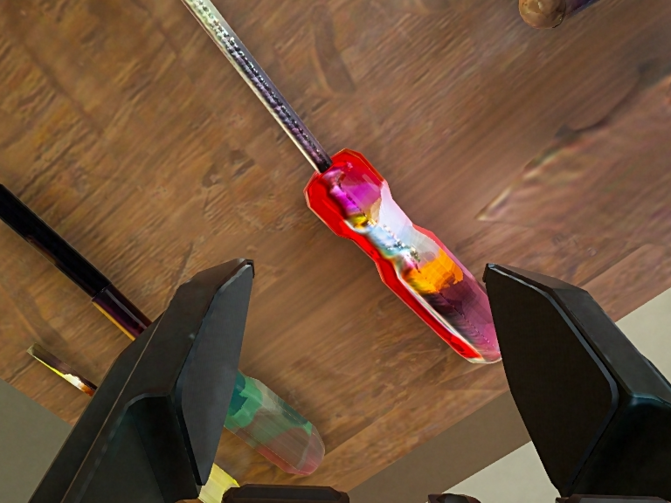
Along the camera's viewing axis, point (65, 368) is 17.6 centimeters out.
The distance from the green-red screwdriver seen at (276, 437) to the multicolored screwdriver seen at (446, 294) is 9.6 centimeters.
The image puts the yellow screwdriver seen at (72, 374) at a depth of 17.6 centimeters.
From the lens, the multicolored screwdriver seen at (446, 294) is about 14.3 centimeters away.
